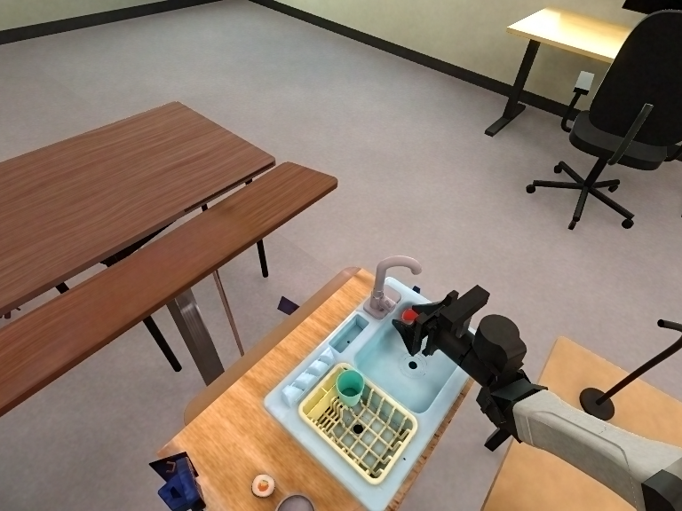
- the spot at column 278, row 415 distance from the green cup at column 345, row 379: 13.4 cm
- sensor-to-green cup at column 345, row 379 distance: 71.1 cm
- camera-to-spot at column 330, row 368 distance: 73.2 cm
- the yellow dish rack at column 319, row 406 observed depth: 68.7 cm
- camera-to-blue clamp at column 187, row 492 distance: 60.1 cm
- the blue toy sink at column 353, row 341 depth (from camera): 77.2 cm
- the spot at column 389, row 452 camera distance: 68.3 cm
